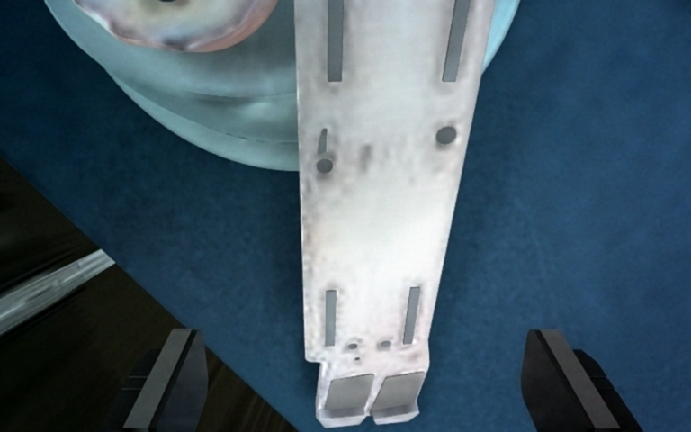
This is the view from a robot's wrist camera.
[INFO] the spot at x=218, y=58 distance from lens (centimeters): 20
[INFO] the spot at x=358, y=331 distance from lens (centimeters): 26
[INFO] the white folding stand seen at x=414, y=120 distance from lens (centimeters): 19
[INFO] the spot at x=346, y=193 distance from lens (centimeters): 21
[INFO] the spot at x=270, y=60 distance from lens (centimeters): 20
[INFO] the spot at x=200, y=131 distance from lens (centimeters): 30
